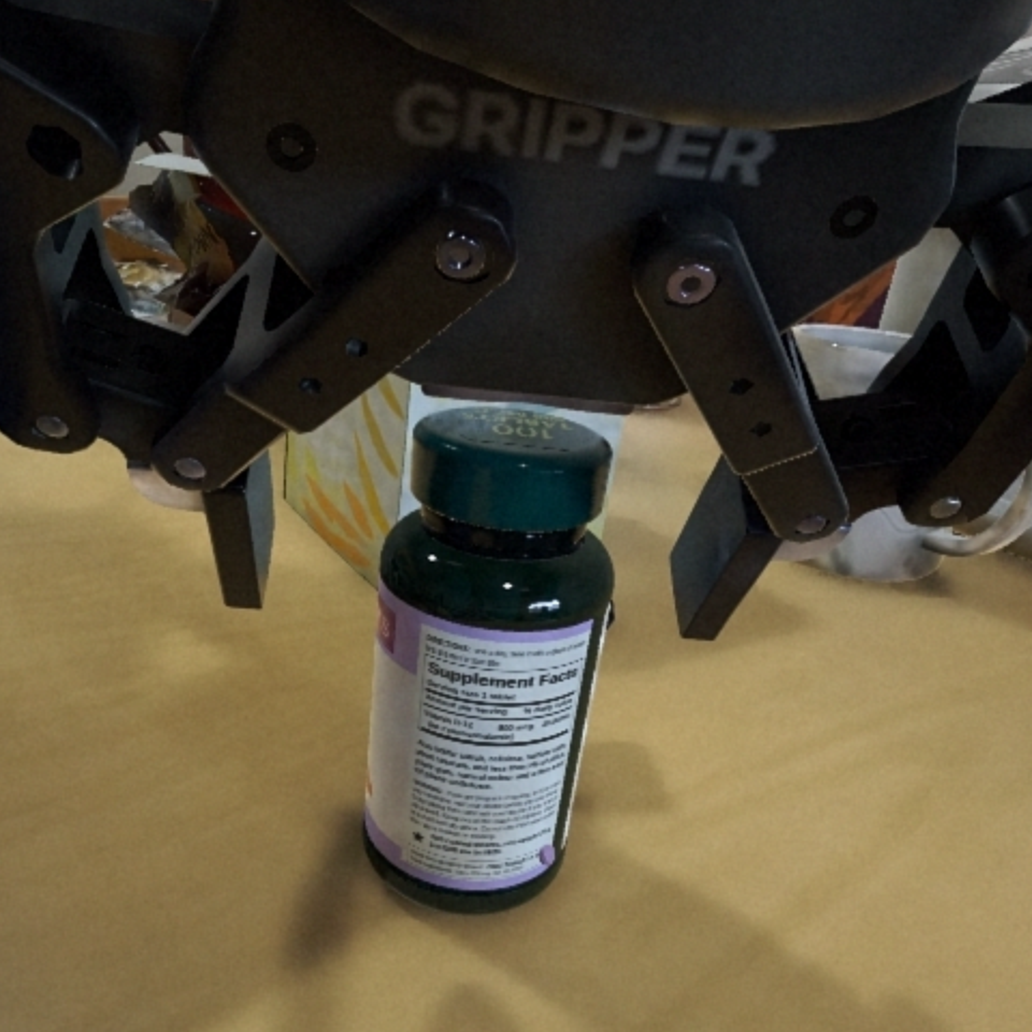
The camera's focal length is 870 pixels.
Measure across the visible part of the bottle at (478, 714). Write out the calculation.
Physical span ≈ 4.7 cm
Edges: (372, 702), (586, 727)
Span in pixels = √((586 − 372)² + (727 − 702)²) = 215 px
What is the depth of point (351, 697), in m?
0.278
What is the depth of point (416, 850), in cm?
19.2
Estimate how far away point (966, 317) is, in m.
0.124
